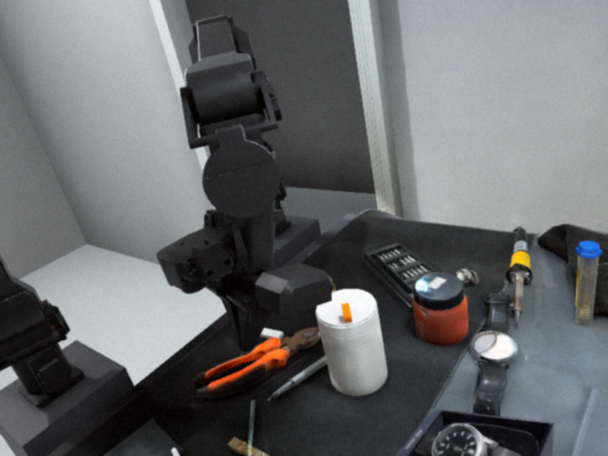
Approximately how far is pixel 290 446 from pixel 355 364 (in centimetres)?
10.2

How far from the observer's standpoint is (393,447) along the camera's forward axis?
425 mm

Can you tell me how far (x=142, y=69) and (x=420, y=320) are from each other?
6.157ft

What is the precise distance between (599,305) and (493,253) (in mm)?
182

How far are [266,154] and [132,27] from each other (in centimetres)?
189.0

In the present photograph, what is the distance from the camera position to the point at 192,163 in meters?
2.095

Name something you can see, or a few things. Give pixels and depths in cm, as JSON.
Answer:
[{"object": "orange handled pliers", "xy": [283, 348], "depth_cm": 56.5}, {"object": "orange jar", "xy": [432, 322], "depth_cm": 51.7}, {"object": "white canister", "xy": [358, 354], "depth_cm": 46.3}, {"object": "clear solder tube", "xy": [585, 294], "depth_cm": 50.1}]

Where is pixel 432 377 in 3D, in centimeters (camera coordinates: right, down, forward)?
(13.9, 16.1, 49.2)

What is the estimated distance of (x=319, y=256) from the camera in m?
0.779

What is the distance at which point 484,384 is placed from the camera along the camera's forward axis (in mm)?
443

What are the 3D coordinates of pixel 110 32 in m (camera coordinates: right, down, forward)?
(-0.854, -0.862, 2.014)

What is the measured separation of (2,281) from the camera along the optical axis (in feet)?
1.732

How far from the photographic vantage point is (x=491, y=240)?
28.17 inches

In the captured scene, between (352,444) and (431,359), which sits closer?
(352,444)

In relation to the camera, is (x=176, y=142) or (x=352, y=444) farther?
(x=176, y=142)

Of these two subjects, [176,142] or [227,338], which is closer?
[227,338]

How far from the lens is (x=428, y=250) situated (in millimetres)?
727

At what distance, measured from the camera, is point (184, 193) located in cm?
224.4
